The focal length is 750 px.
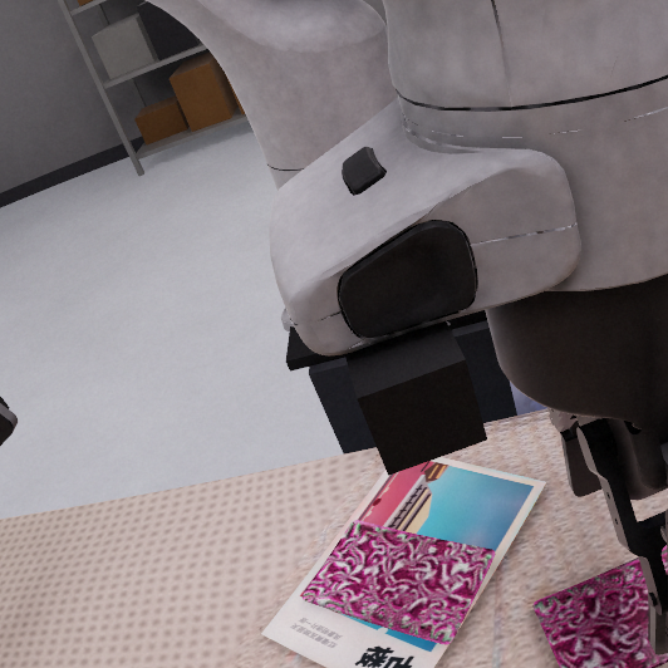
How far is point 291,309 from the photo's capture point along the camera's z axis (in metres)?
0.167

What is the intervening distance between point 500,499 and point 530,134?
279 mm

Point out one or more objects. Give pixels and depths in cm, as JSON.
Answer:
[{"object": "magenta patterned card deck", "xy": [391, 588], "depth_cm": 36.2}]

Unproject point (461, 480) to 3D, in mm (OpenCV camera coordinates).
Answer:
(71, 81, 410)

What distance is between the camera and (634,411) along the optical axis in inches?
7.49

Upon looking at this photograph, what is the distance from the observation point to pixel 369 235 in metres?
0.159

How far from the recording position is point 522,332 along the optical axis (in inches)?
7.60

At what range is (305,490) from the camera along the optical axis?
449 mm

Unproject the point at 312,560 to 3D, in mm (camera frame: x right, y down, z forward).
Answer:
(-12, 124, 401)

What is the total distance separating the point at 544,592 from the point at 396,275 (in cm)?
23.6

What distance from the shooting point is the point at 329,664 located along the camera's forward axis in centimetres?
33.7

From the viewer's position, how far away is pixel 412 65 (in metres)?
0.158

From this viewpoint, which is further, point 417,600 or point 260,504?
point 260,504

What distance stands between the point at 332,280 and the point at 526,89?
0.189ft

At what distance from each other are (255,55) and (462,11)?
0.328m

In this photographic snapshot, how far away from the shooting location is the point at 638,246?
155 mm
